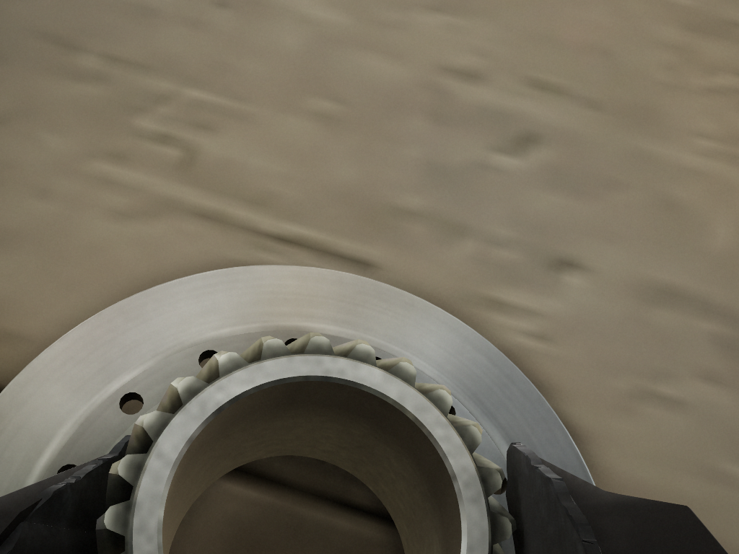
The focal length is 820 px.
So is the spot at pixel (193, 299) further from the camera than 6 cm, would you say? yes
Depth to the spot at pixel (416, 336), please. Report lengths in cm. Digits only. 15
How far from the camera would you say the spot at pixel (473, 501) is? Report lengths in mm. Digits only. 95
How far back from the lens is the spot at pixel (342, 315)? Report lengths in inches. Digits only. 6
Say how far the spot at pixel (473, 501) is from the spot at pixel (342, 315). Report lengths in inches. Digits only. 2
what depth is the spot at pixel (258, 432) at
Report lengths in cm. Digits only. 12
